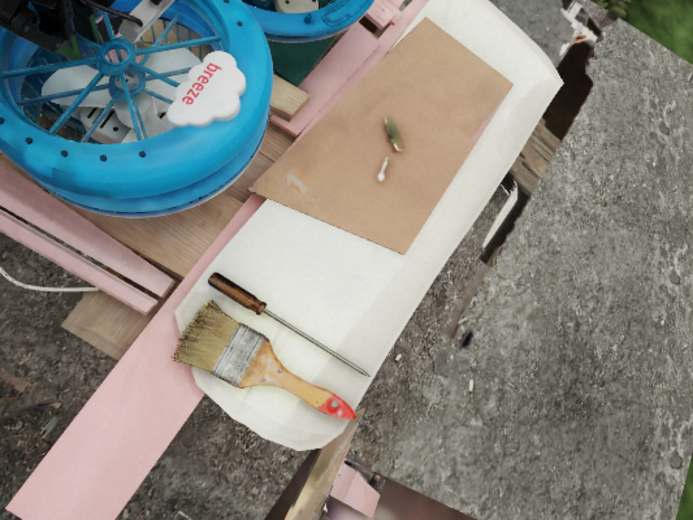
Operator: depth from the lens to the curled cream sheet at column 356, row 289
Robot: Close to 633 mm.
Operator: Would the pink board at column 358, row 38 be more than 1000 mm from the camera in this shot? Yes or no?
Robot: no
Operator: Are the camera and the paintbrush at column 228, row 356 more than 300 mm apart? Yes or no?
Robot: yes
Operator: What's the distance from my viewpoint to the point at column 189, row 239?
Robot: The depth is 636 mm.
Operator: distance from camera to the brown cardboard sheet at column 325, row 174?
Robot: 671 mm or so.
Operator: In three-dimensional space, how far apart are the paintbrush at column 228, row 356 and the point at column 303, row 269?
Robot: Looks like 138 mm.
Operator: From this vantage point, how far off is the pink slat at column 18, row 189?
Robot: It's 591 mm away.
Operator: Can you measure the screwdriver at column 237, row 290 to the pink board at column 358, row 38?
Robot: I get 456 mm.
